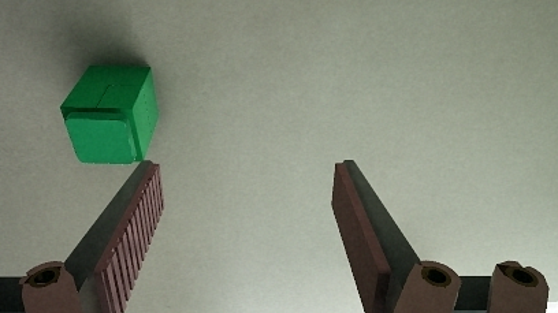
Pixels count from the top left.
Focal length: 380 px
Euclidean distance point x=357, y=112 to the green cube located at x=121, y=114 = 12.6 cm
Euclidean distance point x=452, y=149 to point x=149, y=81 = 18.0 cm
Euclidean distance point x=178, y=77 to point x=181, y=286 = 20.7 cm
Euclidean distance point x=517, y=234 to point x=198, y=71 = 26.2 cm
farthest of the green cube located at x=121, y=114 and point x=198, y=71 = Point x=198, y=71
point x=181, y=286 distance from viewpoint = 33.2 cm
